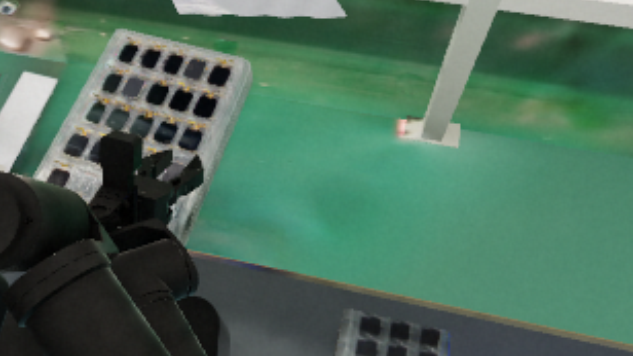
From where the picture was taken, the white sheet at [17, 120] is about 1.101 metres away.
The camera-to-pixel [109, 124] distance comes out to 1.033 metres.
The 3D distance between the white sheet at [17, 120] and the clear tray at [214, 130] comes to 0.417 metres.
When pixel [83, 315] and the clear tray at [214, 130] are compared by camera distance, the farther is the clear tray at [214, 130].
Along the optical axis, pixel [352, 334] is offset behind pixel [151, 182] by 0.574 metres.
